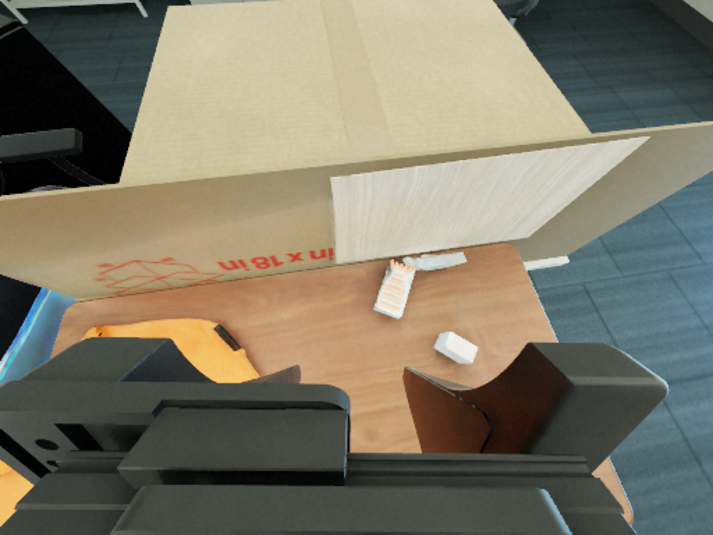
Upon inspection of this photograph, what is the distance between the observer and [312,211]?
0.740 ft

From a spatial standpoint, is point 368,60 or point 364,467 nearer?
point 364,467

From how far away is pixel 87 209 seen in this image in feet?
0.598

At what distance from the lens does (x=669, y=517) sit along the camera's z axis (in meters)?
0.832

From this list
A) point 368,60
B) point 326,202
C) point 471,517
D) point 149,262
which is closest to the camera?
point 471,517

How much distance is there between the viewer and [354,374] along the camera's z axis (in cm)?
27.8

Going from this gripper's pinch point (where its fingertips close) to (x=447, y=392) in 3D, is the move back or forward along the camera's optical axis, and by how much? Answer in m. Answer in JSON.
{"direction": "back", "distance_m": 0.065}

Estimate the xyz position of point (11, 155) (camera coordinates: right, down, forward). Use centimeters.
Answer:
(-72.3, -23.5, 46.1)

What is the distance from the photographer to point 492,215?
281mm

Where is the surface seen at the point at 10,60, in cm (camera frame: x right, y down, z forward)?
(-105.7, -63.2, 67.1)

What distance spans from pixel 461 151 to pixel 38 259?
16.89 inches

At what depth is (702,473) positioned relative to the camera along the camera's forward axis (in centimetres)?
88.3

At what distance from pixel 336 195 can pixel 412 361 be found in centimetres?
22.4

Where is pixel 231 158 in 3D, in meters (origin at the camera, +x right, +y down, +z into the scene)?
(-0.127, -0.112, 0.224)

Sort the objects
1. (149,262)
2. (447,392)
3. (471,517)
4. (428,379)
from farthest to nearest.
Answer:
(149,262), (428,379), (447,392), (471,517)

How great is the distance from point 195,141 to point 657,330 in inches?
75.14

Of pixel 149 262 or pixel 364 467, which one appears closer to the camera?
pixel 364 467

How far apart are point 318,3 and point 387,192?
1.194 ft

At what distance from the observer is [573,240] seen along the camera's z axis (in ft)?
1.304

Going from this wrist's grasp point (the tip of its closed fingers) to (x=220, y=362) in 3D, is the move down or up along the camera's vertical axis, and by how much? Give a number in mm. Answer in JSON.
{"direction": "down", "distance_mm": 50}

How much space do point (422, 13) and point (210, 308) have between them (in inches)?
21.08

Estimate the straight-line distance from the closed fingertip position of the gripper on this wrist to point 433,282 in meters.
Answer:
0.215

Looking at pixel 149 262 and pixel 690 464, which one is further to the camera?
pixel 690 464

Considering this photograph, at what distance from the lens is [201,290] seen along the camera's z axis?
31.3 cm

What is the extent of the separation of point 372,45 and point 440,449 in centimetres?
43.3

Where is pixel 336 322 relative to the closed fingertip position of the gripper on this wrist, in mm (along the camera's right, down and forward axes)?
(-25, 5, 150)

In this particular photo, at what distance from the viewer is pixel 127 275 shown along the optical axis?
0.900 feet
